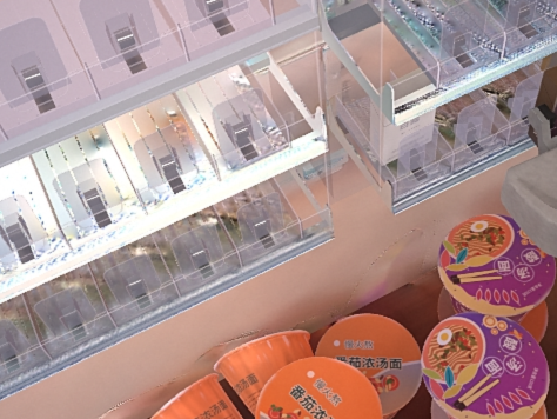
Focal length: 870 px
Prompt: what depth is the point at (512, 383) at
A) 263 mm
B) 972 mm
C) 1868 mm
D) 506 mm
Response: B

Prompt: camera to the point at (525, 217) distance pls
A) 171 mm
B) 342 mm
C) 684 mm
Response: C

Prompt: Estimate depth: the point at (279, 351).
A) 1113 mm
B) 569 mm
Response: A

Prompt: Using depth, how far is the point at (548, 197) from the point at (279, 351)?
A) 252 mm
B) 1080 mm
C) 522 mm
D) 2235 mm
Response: C

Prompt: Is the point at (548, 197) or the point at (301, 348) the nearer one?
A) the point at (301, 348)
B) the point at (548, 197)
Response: B

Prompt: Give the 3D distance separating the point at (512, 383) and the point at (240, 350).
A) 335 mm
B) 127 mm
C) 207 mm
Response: A

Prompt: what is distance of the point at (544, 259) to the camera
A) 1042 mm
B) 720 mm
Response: A

